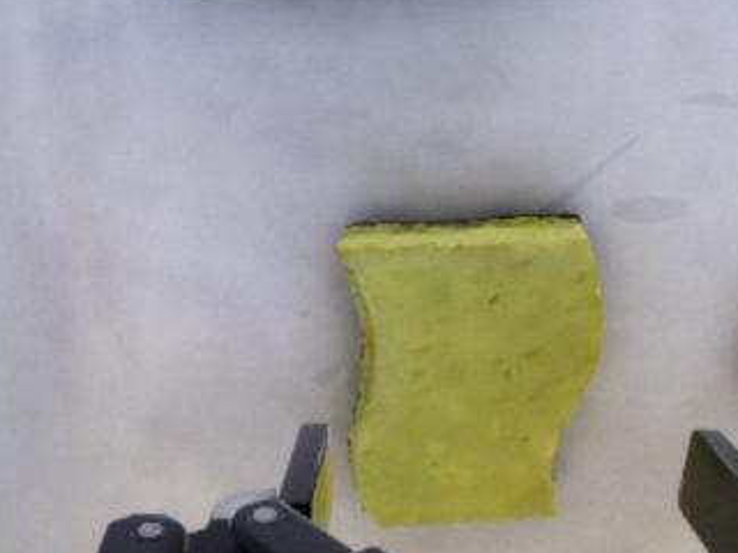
The yellow green sponge at column 478, row 349 and point column 14, row 148: which is further from the camera?
the yellow green sponge at column 478, row 349

Is point column 570, row 173 out past 26 centimetres from the camera? Reply YES or NO.
NO

between point column 580, row 432 and point column 413, row 226 which is further from camera
point column 580, row 432

How far would I have to move to get from point column 215, row 134 to the yellow green sponge at column 478, row 349 in a straight line? A rough figure will do.
10 centimetres

How far is point column 215, row 134 from where the picture was taken? A rough figure will do.
19 centimetres

